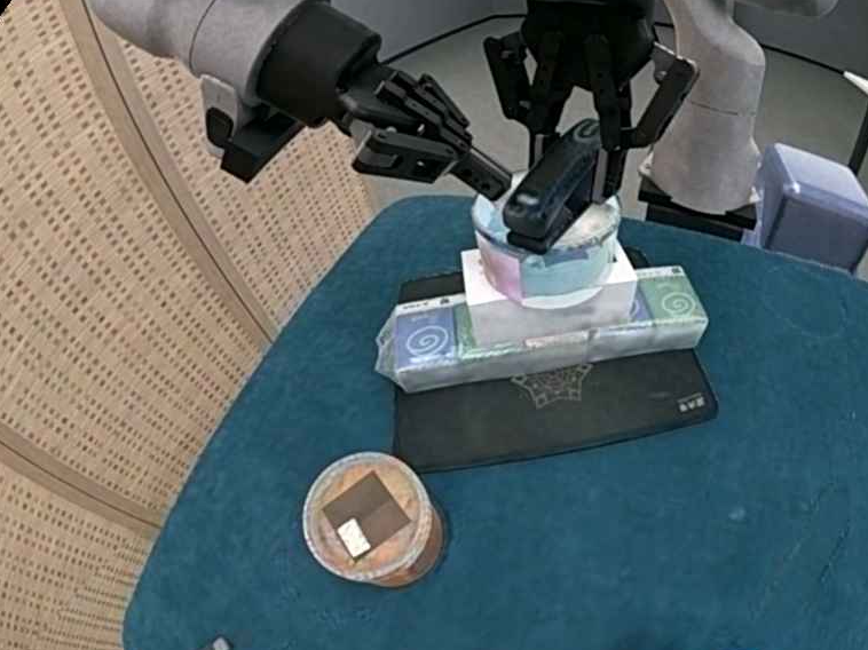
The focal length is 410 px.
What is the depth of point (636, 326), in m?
0.327
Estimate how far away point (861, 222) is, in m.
0.451
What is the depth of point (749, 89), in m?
0.337
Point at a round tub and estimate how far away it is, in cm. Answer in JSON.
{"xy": [531, 277], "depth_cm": 25.9}
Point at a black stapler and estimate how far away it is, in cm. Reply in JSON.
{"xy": [560, 193], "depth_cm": 21.8}
